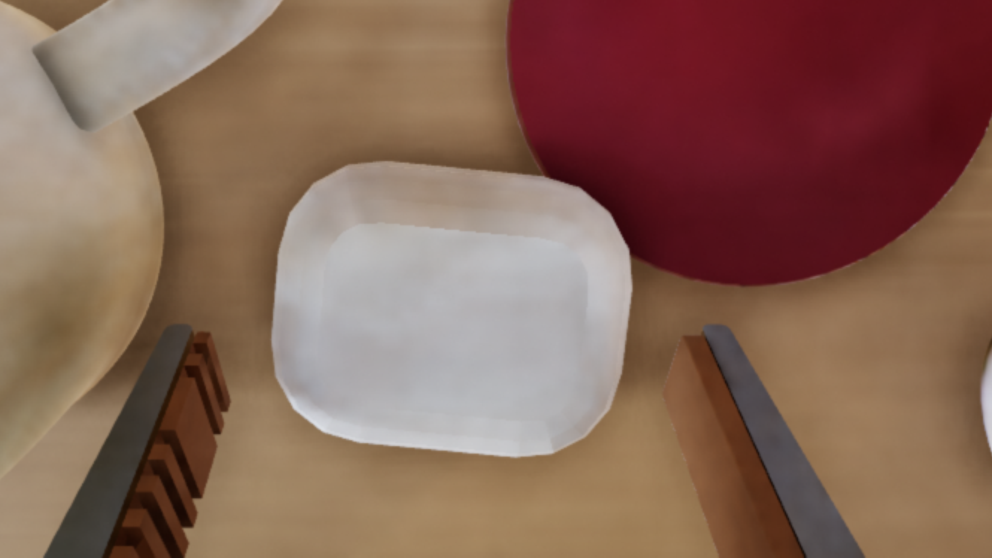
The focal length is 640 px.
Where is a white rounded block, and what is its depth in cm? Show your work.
Pixel: (516, 336)
Opposite edges: (274, 292), (628, 326)
Apparent size = √((628 - 274)² + (326 - 292)²) = 356 px
Actual size ≈ 5.4 cm
Depth = focal length · actual size / apparent size = 640 · 5.4 / 356 = 9.7 cm
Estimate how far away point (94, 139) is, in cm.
8.6
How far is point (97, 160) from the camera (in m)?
0.09
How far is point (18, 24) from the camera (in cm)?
8.4
